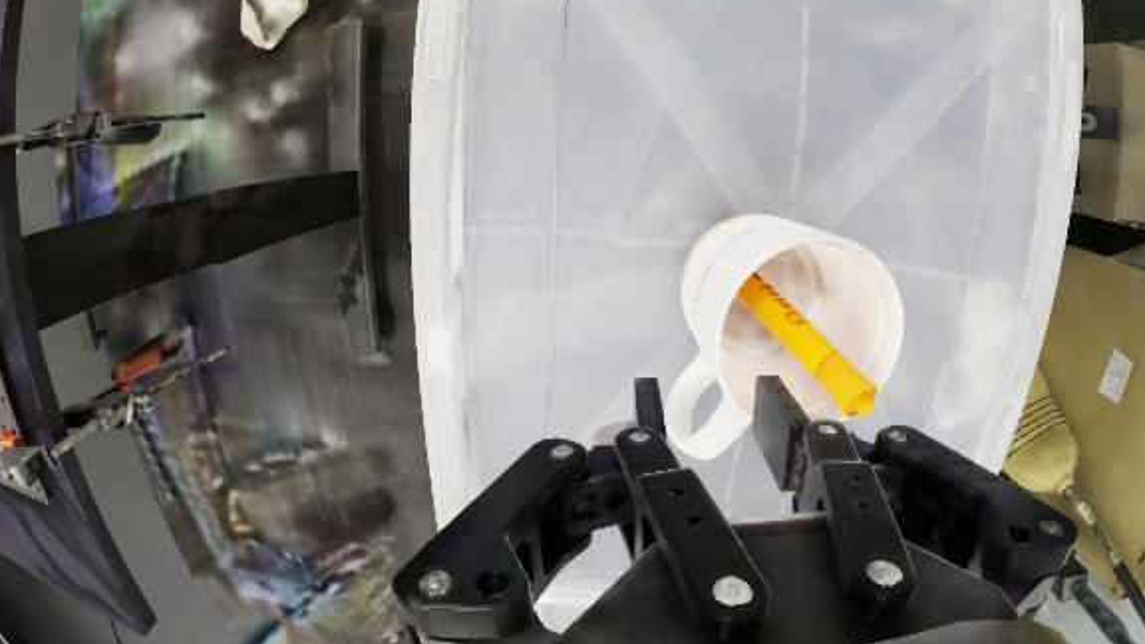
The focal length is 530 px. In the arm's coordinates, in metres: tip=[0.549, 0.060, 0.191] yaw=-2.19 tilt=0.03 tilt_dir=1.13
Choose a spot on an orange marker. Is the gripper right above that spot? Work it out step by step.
Orange marker: at (770, 315)
Where the gripper would land: (670, 291)
Offset right in the picture ~ 0.044 m
Offset up in the picture ~ 0.006 m (as if seen from straight overhead; perspective puts the point's pixel below the landing spot)
Picture right, in the arm's axes = (cos(yaw), sin(yaw)) = (cos(-2.19), sin(-2.19)) = (-0.580, -0.814)
Picture up, in the arm's axes = (-sin(yaw), cos(yaw)) = (0.814, -0.580)
Move = offset right * picture right + offset up * picture up = 0.044 * (-0.580, -0.814) + 0.006 * (0.814, -0.580) = (-0.021, -0.039) m
Goal = tip + move = (0.549, 0.060) + (-0.021, -0.039) = (0.528, 0.021) m
Length of the move = sqrt((-0.021)**2 + (-0.039)**2) = 0.044 m
Lined up (within 0.02 m)? 0.044 >= 0.02, so no
